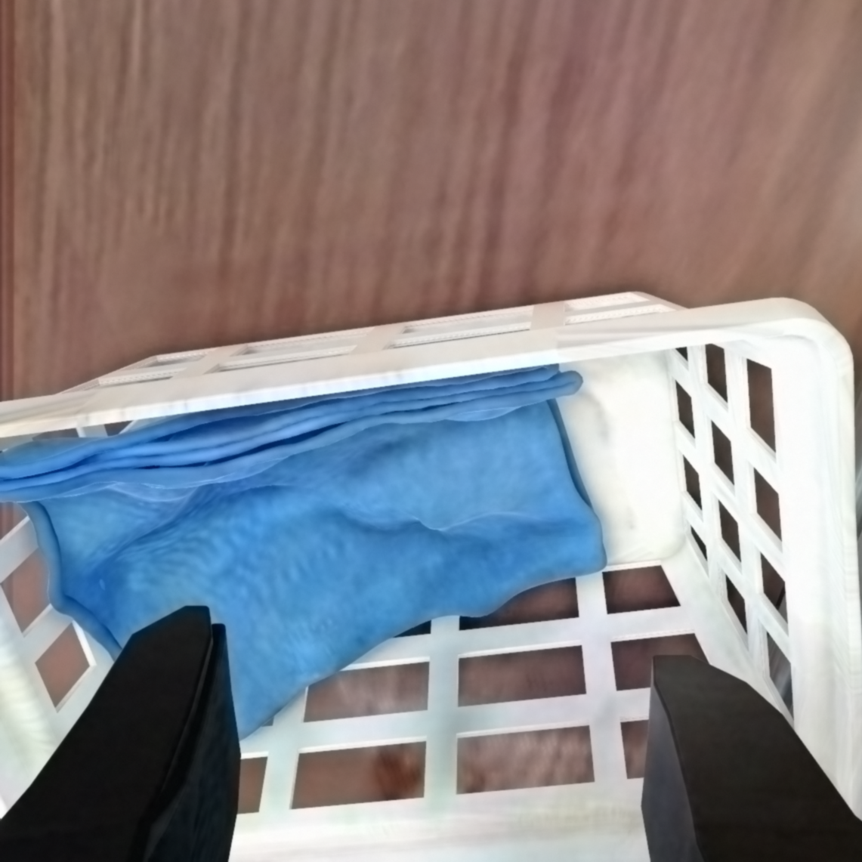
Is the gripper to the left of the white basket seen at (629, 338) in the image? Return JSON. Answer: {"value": true}
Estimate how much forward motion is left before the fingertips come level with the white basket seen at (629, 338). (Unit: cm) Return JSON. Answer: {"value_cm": 2.8}
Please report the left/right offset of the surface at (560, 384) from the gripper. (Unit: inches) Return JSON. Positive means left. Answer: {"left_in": -0.7}
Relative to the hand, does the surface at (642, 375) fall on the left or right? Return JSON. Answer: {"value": "right"}
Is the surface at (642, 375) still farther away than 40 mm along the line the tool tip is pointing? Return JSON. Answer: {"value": true}
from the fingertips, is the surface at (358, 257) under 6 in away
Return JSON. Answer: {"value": true}
